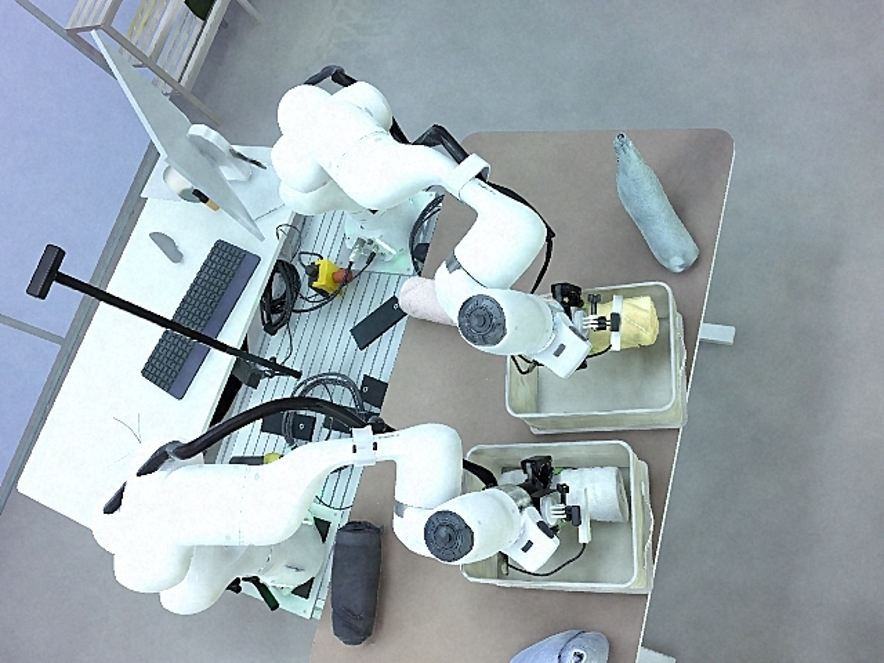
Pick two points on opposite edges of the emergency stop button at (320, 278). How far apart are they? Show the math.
True span: about 8.6 cm
Endpoints: (314, 291), (330, 261)
Span in the image = sqrt((330 - 314)^2 + (291 - 261)^2) = 34 px
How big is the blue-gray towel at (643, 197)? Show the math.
True span: about 25.6 cm
Endpoints: (614, 147), (684, 269)
Span in the image = sqrt((684 - 614)^2 + (269 - 147)^2) = 141 px
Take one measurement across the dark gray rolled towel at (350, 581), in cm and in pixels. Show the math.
True span: about 9.2 cm
Endpoints: (330, 580), (379, 584)
Span in the image = sqrt((379 - 330)^2 + (584 - 580)^2) = 49 px
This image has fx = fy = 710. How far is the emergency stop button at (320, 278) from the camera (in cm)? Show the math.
Depth = focal length * true span / span in the image = 710 * 8.6 / 34 = 179.6 cm
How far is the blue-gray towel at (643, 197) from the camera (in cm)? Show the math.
Depth = focal length * true span / span in the image = 710 * 25.6 / 141 = 128.9 cm
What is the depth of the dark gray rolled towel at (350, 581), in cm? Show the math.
Depth = focal length * true span / span in the image = 710 * 9.2 / 49 = 133.3 cm
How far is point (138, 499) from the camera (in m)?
1.007
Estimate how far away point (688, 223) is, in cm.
134.4
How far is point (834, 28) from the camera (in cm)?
230.6
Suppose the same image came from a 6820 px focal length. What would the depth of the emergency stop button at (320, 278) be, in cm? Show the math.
Depth = focal length * true span / span in the image = 6820 * 8.6 / 34 = 1725.1 cm
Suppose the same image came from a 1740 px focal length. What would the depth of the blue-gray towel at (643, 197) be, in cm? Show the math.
Depth = focal length * true span / span in the image = 1740 * 25.6 / 141 = 315.9 cm
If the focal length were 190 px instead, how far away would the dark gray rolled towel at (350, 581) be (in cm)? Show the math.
Depth = focal length * true span / span in the image = 190 * 9.2 / 49 = 35.7 cm
